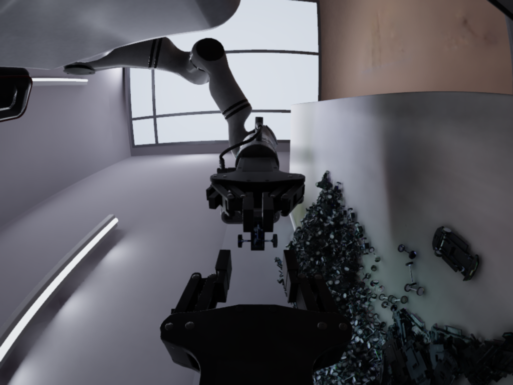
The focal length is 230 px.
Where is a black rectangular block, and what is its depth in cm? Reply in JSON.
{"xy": [258, 226], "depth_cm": 15.8}
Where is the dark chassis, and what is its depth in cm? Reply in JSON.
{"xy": [465, 260], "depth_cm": 14.2}
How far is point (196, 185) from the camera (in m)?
1.89
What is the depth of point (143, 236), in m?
1.10
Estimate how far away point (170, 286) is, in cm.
76.9
